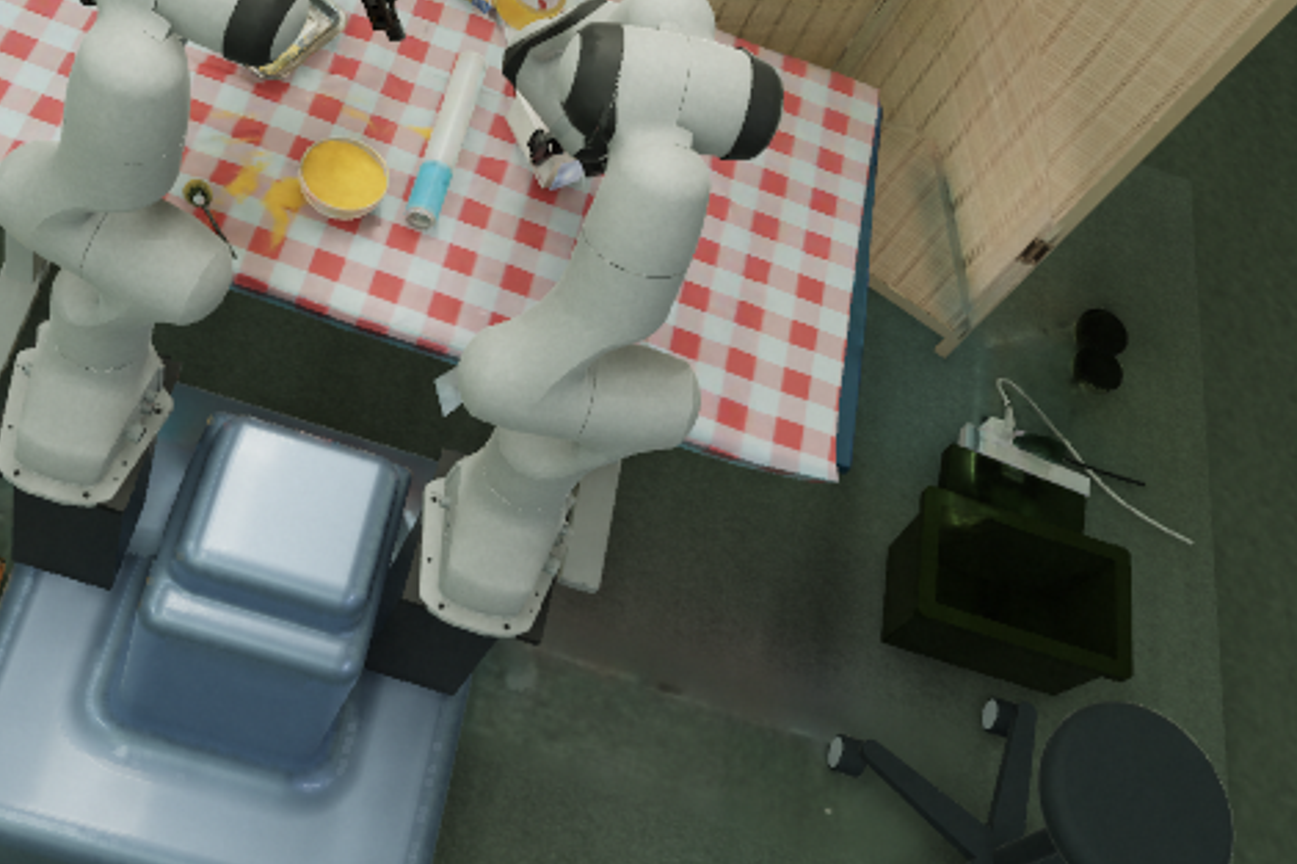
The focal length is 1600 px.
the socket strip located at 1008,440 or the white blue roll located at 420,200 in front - the white blue roll
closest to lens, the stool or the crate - the stool
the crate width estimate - 29cm
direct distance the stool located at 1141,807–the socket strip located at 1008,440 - 94cm
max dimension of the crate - 43cm
